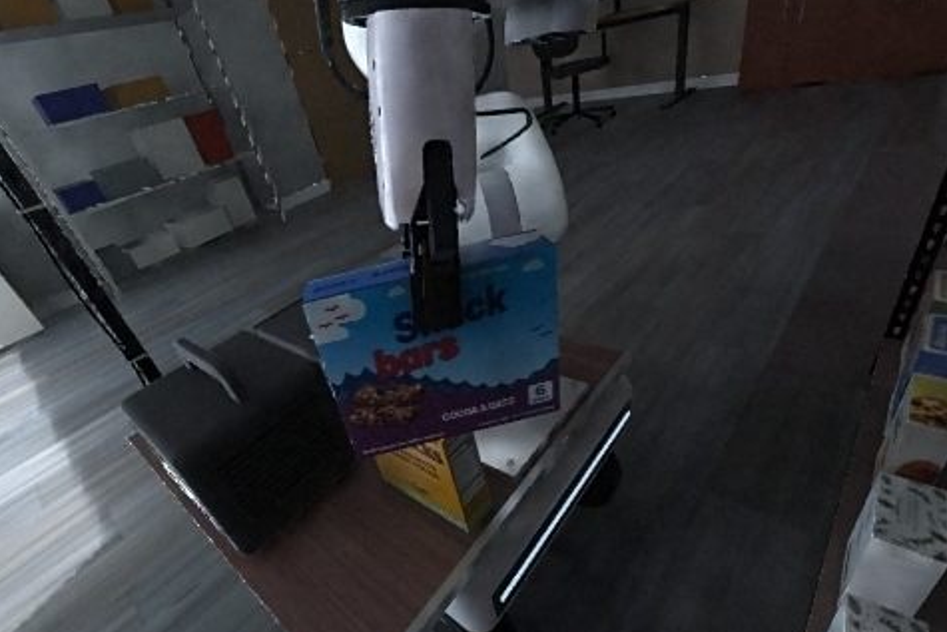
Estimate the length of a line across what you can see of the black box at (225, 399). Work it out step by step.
Physical span ≈ 27.3 cm
Edge pixels: (173, 341), (314, 498)
Span in the image = √((314 - 173)² + (498 - 341)²) = 211 px
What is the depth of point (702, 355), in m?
1.287
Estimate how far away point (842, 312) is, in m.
1.311
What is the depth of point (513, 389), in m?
0.341
